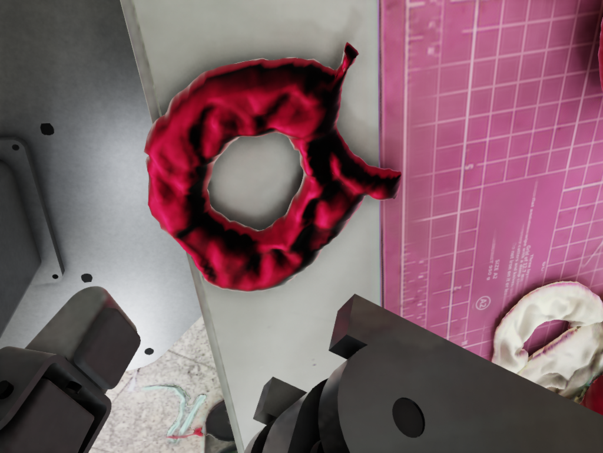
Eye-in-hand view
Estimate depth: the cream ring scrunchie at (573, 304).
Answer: Roughly 26.4 cm.
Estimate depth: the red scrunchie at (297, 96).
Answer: Roughly 16.5 cm.
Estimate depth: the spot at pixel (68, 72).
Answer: Roughly 43.2 cm.
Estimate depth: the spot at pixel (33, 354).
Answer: Roughly 11.0 cm.
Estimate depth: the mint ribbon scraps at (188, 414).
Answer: Roughly 125.6 cm.
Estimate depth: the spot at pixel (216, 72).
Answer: Roughly 16.0 cm.
